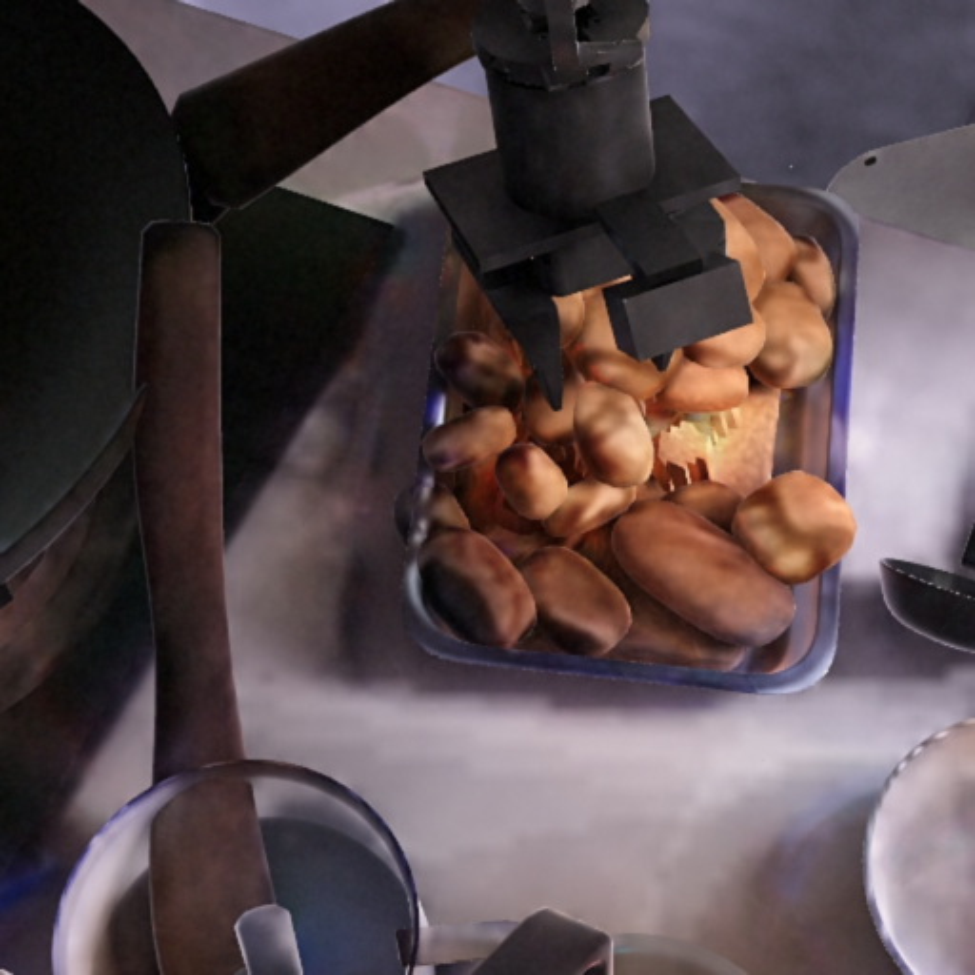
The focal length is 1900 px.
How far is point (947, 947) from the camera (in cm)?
72.4
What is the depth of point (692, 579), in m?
0.762
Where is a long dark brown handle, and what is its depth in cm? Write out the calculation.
Location: (195, 471)
Edge pixels: (170, 221), (198, 765)
Apparent size = √((198 − 170)² + (765 − 221)²) = 545 px
Real size ≈ 20.1 cm
Distance from the camera = focal length × real size ÷ apparent size = 1900 × 20.1 ÷ 545 = 70.1 cm
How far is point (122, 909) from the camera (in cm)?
74.5
